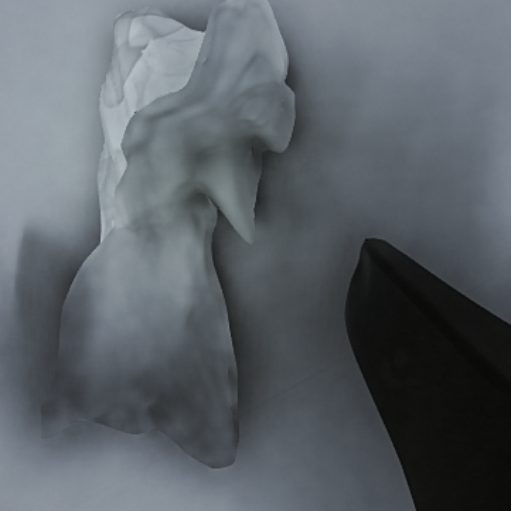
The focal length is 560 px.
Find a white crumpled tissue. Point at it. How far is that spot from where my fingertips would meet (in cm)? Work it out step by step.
Where the fingertips would meet: at (172, 277), depth ~ 12.2 cm
White crumpled tissue: at (171, 108), depth ~ 10.8 cm
Forward = object depth - fingertip depth = 10.8 - 12.2 = -1.4 cm
Right of the fingertips ~ 0.0 cm
Down from the fingertips ~ -3.5 cm
Total distance = sqrt(forward**2 + right**2 + down**2) = sqrt((-1.4)**2 + 0.0**2 + (-3.5)**2) = 3.8 cm
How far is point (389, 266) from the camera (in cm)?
10.4
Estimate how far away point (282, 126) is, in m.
0.120
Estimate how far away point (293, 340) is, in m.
0.146
